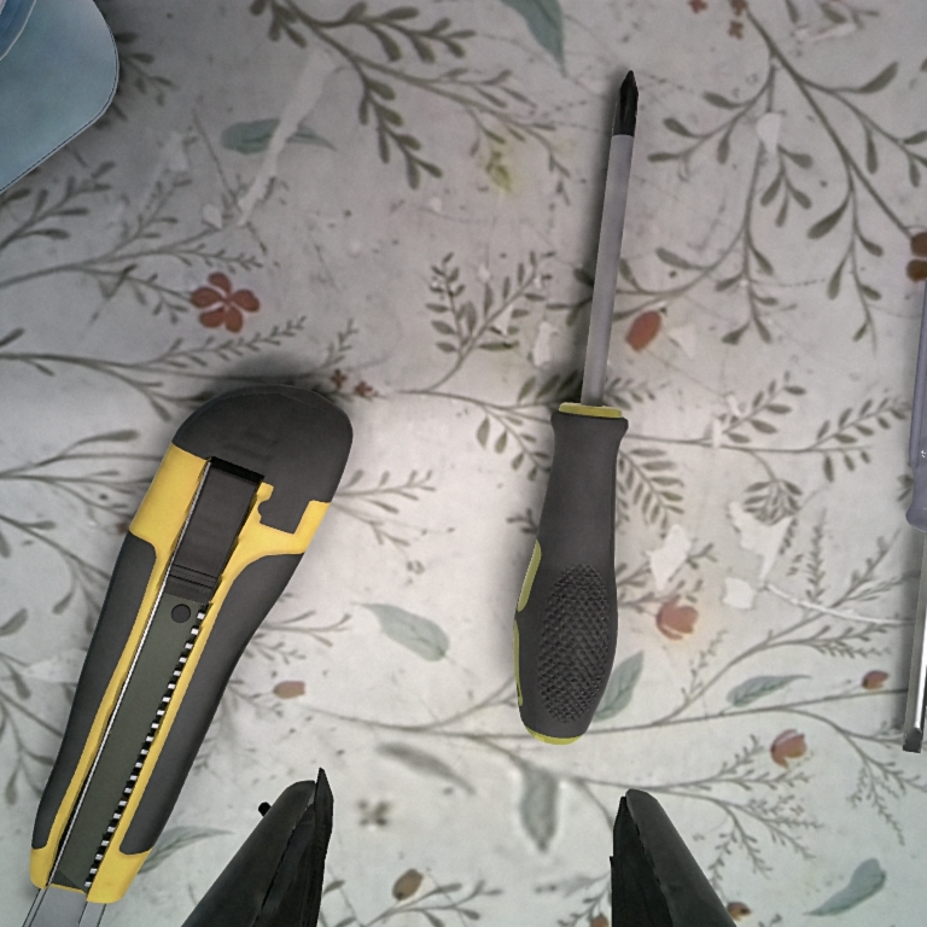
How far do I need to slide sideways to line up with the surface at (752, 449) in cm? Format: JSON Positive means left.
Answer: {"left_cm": -7.3}
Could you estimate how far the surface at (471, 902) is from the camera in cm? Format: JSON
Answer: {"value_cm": 22.6}
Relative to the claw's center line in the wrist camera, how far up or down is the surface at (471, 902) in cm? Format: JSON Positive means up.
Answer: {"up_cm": -13.3}
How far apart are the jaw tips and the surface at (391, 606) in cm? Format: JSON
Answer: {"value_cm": 10.6}
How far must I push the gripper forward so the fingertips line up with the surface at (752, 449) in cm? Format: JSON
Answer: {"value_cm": 12.0}
